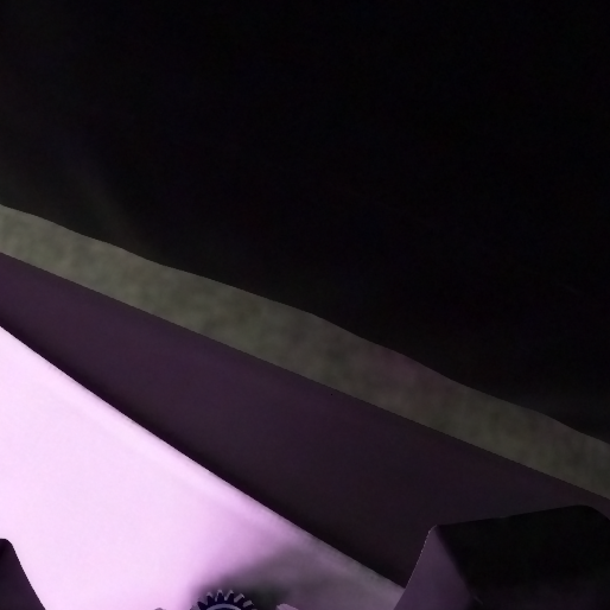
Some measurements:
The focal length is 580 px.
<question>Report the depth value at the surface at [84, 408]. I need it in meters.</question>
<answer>0.172 m</answer>
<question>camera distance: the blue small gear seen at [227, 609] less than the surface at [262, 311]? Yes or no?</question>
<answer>yes</answer>
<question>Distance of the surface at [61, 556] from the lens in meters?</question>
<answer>0.152 m</answer>
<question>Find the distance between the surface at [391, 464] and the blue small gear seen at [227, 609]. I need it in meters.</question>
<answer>0.075 m</answer>
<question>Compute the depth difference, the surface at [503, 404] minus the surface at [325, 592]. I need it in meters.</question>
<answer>0.866 m</answer>
